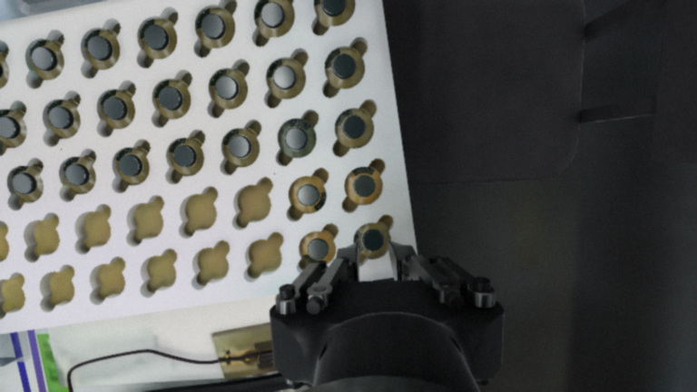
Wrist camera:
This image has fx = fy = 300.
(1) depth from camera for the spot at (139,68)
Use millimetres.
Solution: 239 millimetres
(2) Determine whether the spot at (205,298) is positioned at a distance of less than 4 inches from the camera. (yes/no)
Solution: no
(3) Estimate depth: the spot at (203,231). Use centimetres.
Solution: 25.6 centimetres
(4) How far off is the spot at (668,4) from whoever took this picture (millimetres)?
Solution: 380 millimetres
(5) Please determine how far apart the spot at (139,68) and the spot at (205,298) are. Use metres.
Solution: 0.195 metres
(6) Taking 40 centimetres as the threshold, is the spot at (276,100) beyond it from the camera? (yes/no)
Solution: no
